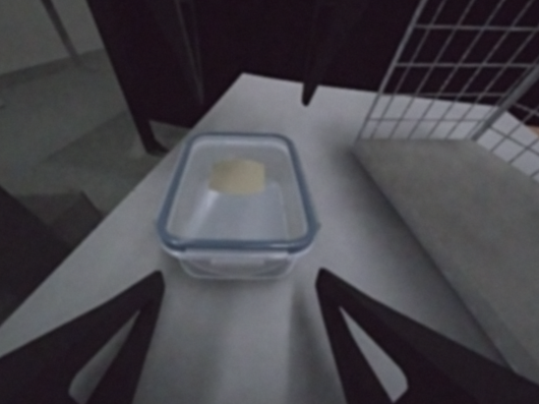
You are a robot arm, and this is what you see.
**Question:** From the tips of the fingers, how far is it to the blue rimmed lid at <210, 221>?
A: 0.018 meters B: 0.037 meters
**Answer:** B

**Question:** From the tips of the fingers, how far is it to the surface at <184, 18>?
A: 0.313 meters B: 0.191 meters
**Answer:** B

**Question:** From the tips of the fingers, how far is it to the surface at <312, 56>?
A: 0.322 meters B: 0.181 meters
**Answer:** B

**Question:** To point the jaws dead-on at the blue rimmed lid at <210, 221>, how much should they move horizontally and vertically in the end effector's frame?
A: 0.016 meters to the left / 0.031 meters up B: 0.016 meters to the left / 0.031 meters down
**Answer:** A

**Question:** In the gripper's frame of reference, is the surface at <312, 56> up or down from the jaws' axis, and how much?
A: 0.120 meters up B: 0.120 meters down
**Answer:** A

